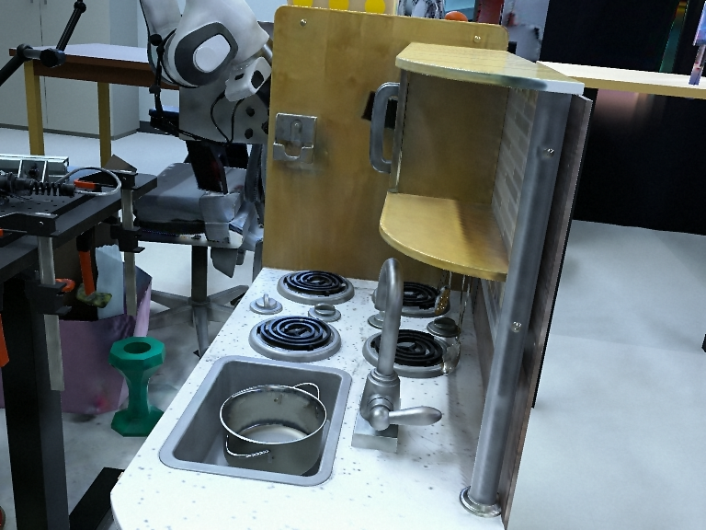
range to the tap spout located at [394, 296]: 76.1 cm.
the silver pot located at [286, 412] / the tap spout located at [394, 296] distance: 25.3 cm.
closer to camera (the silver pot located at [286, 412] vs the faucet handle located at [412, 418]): The faucet handle.
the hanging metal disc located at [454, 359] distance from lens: 83.8 cm.
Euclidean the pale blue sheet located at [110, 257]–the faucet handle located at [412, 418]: 114.2 cm.
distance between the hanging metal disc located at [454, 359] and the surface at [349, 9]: 64.5 cm.
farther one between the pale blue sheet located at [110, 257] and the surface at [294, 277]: The pale blue sheet located at [110, 257].
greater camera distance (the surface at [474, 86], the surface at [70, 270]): The surface at [70, 270].
